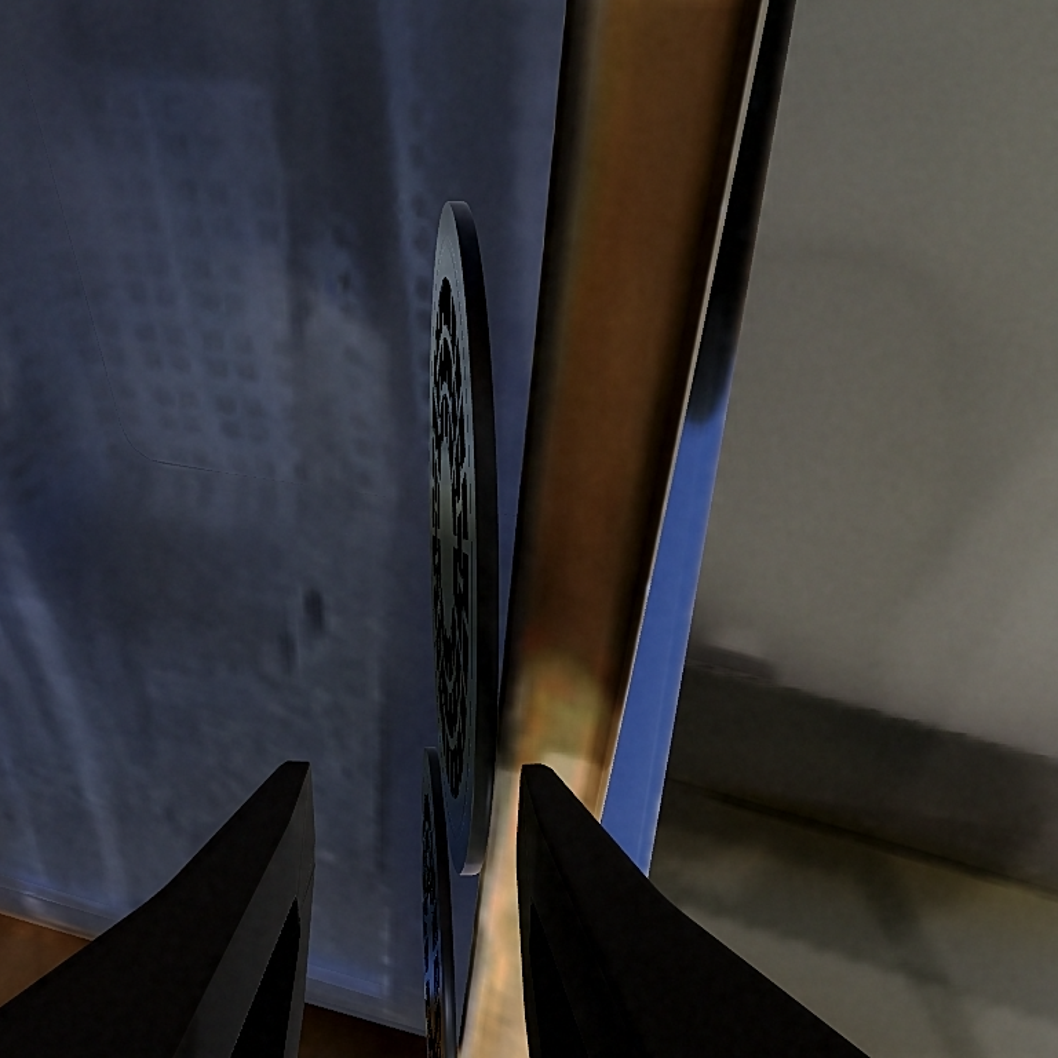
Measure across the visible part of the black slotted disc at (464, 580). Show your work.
Actual size ≈ 8.8 cm
Edges: (464, 201), (464, 874)
Size in the image = 874 - 201 = 673 px
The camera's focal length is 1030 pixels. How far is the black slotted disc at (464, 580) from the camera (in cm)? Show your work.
Distance from the camera = focal length · actual size / size in the image = 1030 · 8.8 / 673 = 13.5 cm
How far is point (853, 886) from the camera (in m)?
0.631
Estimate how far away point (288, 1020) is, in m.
0.099
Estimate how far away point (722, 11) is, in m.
0.080
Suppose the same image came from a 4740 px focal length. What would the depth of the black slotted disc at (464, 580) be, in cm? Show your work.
Distance from the camera = focal length · actual size / size in the image = 4740 · 8.8 / 673 = 62.0 cm
